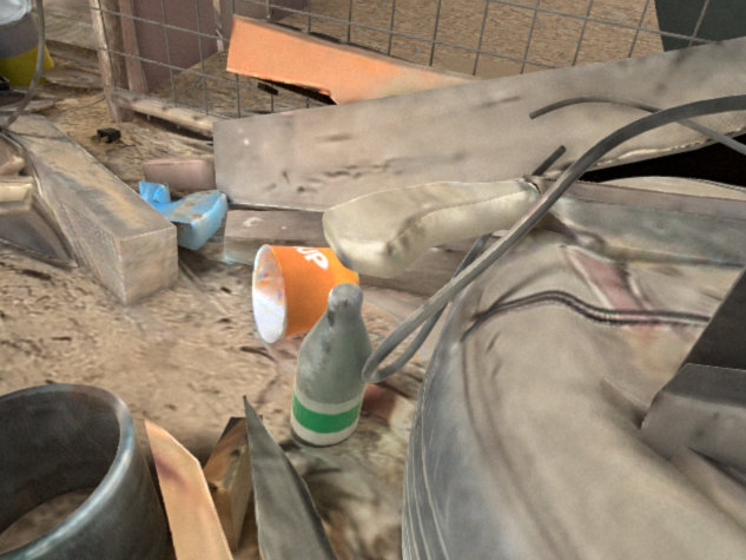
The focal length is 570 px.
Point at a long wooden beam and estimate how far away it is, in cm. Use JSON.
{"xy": [124, 256], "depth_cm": 53.4}
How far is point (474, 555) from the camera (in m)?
0.247
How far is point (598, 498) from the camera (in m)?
0.229
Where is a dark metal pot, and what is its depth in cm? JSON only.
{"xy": [1, 466], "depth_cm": 37.1}
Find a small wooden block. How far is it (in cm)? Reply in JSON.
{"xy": [7, 193], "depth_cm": 59.7}
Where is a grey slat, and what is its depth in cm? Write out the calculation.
Location: (285, 545)
Endpoints: (259, 551), (322, 524)
Size in the image = √((322 - 259)² + (551 - 524)²) = 69 px
True size ≈ 4.0 cm
Depth = focal length × true size / size in the image = 570 × 4.0 / 69 = 33.0 cm
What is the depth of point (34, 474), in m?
0.390
